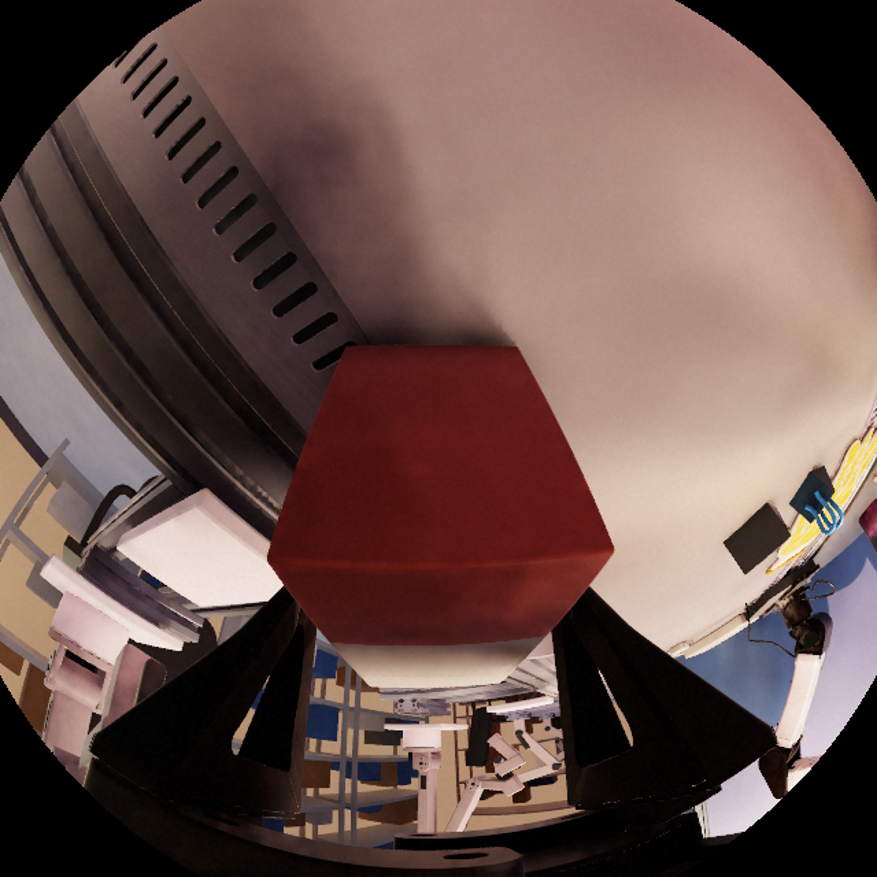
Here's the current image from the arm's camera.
[request] Based on this wrist cam shot, is the binder clip at (x=806, y=498) left of where the TCP is now?
[reply] no
[request] Does the spot at (x=241, y=577) lie left or right of the jaws?
[reply] left
[request] how far should the hand go to the side and up or down to be in front of the spot at (x=193, y=514)
Report lengths in cm. Round it.
[reply] 9 centimetres to the left, then 1 centimetre up
[request] how far do my fingers have to go to hit the spot at (x=114, y=561), each way
Report lengths in cm. Round it.
[reply] 30 centimetres to the left, then 11 centimetres down, then 7 centimetres forward
[request] In the direction the gripper is pointing, how far off is the binder clip at (x=806, y=498)? Report lengths in cm. Round it.
[reply] 5 centimetres
[request] What is the forward (approach-axis) distance from the jaw tips to the spot at (x=241, y=577)? Report lengths in cm. Round it.
[reply] 3 centimetres
